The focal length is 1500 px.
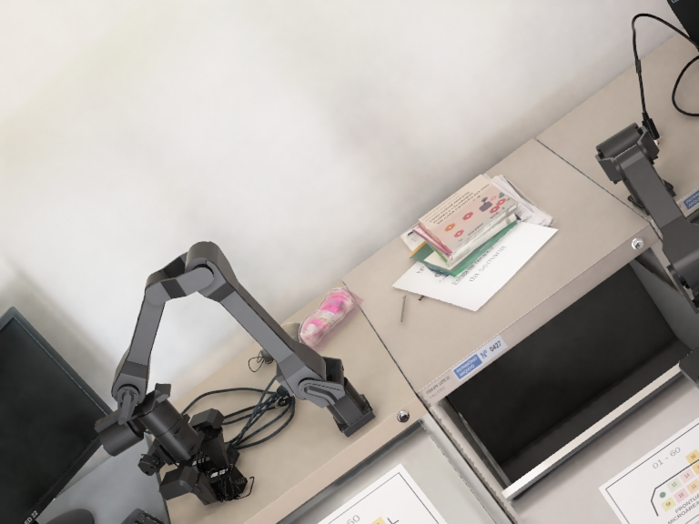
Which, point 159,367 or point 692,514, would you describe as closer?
point 692,514

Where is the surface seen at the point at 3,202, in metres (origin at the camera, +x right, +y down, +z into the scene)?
(-0.651, -0.112, 2.826)

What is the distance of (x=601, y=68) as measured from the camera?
3.016 metres

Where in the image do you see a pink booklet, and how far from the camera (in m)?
(460, 227), 2.789 m

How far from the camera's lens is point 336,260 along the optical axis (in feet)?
9.893

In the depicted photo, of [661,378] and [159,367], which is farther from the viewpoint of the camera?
[159,367]

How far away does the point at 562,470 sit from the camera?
2195mm

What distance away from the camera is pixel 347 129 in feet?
9.628

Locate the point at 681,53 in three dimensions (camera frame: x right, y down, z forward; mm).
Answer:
(645, -406, 2923)

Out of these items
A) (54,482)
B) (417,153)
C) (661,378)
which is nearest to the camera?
(661,378)

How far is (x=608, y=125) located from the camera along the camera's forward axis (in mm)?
2861

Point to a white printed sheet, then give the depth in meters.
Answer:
(450, 288), 2.692 meters

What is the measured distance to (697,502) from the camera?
225.6cm

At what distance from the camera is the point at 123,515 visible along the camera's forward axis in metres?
2.769

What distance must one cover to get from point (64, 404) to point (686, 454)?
3.945ft

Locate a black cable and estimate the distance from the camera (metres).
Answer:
(281, 405), 2.667 metres

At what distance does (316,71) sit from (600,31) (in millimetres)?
580

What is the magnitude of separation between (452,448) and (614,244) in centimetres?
43.4

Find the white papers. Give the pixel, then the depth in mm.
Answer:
(524, 200), 2803 mm

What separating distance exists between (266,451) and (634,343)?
0.706 meters

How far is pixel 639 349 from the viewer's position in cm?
276.8
